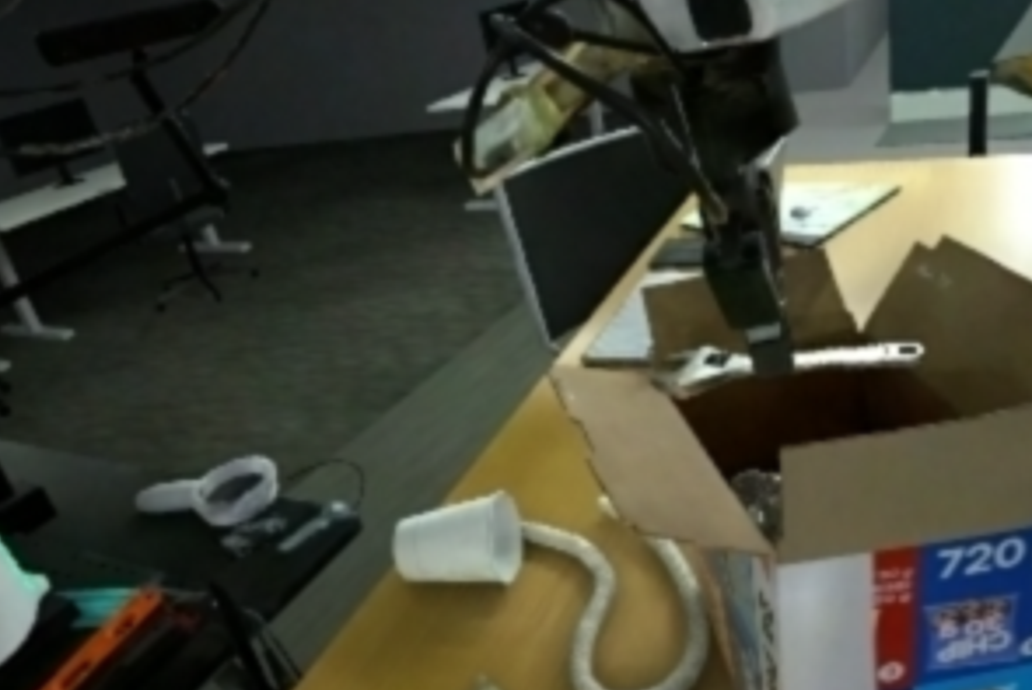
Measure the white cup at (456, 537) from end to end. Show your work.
Real size ≈ 12.7 cm
Endpoints: (396, 537), (521, 537)
Size in pixels = 521 - 396 = 125 px
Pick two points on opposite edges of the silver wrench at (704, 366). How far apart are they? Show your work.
Real size ≈ 5.3 cm
Endpoints: (652, 385), (737, 356)
Size in pixels = sqrt((737 - 652)^2 + (385 - 356)^2) = 90 px
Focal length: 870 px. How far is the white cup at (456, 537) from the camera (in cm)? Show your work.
Distance from the camera = focal length * real size / size in pixels = 870 * 12.7 / 125 = 88.4 cm
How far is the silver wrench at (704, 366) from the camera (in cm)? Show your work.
Distance from the camera = focal length * real size / size in pixels = 870 * 5.3 / 90 = 51.2 cm
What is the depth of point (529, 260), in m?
1.76
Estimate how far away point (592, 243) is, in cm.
185.9
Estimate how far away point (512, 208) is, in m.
1.73
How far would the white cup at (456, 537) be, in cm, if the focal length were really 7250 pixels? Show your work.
Distance from the camera = focal length * real size / size in pixels = 7250 * 12.7 / 125 = 736.6 cm
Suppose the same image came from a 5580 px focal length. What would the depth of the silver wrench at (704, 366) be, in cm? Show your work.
Distance from the camera = focal length * real size / size in pixels = 5580 * 5.3 / 90 = 328.6 cm
